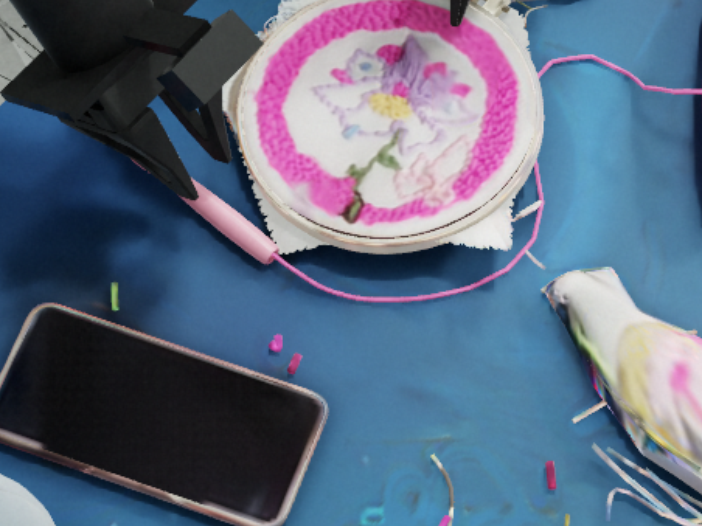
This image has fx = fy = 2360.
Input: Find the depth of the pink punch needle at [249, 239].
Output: 4.0 ft
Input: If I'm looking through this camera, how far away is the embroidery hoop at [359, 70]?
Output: 4.2 ft
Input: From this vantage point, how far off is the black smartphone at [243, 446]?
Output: 3.9 ft
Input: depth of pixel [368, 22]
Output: 4.2 ft
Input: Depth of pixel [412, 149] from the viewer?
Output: 4.1 ft
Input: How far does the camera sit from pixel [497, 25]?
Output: 4.2 ft
